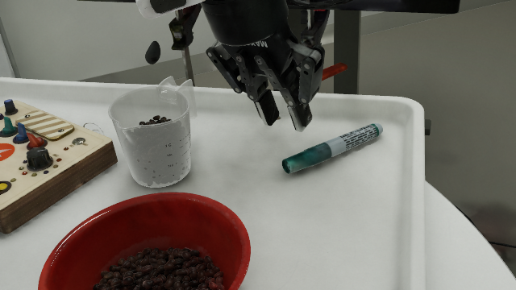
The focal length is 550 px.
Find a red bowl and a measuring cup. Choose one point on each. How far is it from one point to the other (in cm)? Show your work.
Red bowl: at (86, 250), depth ≈ 47.0 cm
Measuring cup: at (160, 147), depth ≈ 56.3 cm
Offset in the image plane ≈ 9.9 cm
Depth offset = 56.3 - 47.0 = 9.3 cm
Straight-line distance = sqrt(offset in the image plane^2 + depth offset^2) = sqrt(9.9^2 + 9.3^2) = 13.6 cm
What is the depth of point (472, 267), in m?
0.479
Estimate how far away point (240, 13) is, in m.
0.477
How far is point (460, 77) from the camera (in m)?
2.313
